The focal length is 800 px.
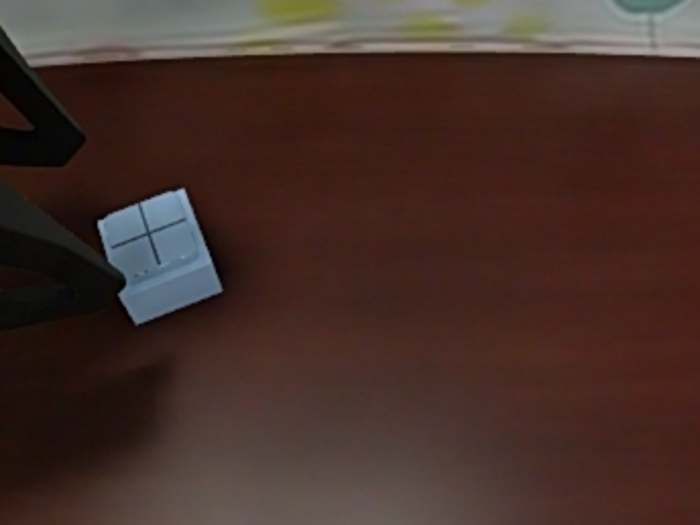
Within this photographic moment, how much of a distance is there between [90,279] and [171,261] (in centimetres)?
4.8

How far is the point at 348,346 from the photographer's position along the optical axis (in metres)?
0.25

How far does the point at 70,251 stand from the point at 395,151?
14.2cm

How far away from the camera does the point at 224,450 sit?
0.24m

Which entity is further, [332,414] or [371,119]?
[371,119]

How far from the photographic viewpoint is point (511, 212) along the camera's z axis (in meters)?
0.28

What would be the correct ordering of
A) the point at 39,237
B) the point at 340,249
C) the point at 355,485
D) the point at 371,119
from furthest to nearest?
the point at 371,119 → the point at 340,249 → the point at 355,485 → the point at 39,237

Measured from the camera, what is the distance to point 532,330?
0.25 meters

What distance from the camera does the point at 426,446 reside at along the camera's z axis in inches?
9.30

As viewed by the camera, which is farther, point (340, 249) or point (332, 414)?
point (340, 249)

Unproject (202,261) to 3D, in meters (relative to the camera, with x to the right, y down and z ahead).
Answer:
(-0.046, 0.000, 0.250)

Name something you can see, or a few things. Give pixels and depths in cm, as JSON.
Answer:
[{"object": "light blue square brick", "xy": [167, 253], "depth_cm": 24.6}]

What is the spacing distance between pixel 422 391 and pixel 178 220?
9.4cm

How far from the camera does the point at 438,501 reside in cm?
22.7

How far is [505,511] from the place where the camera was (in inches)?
8.84

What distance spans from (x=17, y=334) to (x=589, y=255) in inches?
7.82

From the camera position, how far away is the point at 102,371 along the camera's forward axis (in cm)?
25.3

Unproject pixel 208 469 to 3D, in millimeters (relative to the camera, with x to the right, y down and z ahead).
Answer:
(-43, 63, 235)
